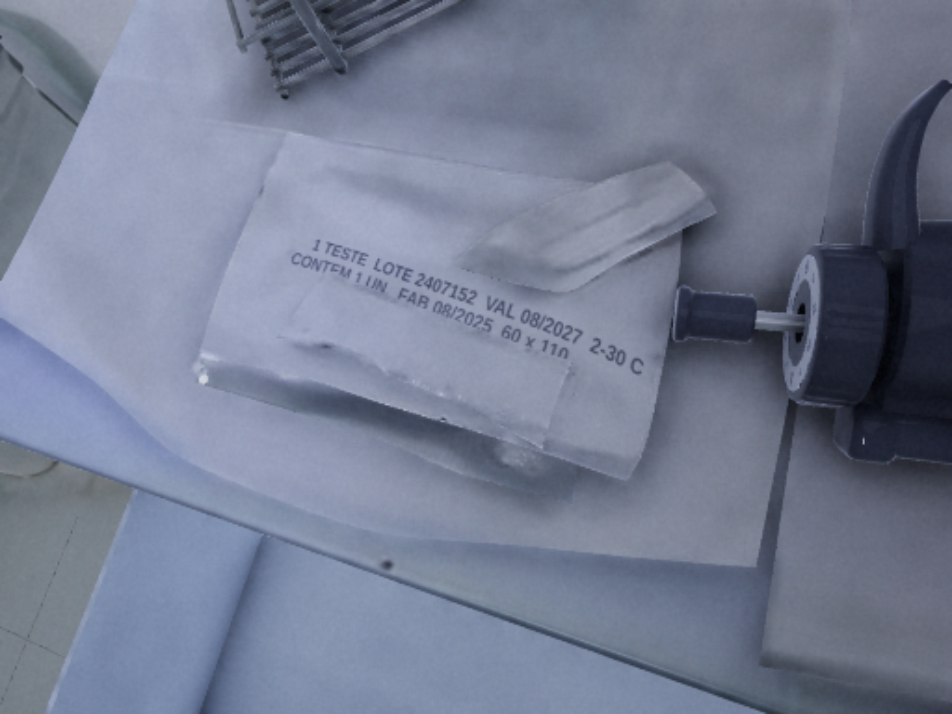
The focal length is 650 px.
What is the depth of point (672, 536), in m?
0.125
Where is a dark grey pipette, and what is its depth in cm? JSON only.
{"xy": [878, 318], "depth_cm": 10.2}
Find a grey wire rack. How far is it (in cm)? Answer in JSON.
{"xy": [302, 15], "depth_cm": 15.2}
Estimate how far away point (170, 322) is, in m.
0.166
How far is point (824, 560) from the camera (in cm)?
11.9
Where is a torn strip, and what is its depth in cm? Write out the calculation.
Pixel: (558, 255)
Edge pixels: (491, 277), (696, 184)
Apparent size = √((696 - 491)² + (277 - 184)²) = 225 px
Physical size ≈ 4.7 cm
Depth = focal length × physical size / apparent size = 650 × 4.7 / 225 = 13.6 cm
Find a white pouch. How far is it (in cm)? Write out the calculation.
Pixel: (294, 240)
Edge pixels: (417, 414), (489, 165)
Apparent size = √((489 - 417)² + (414 - 165)²) = 259 px
Physical size ≈ 6.1 cm
Depth = focal length × physical size / apparent size = 650 × 6.1 / 259 = 15.3 cm
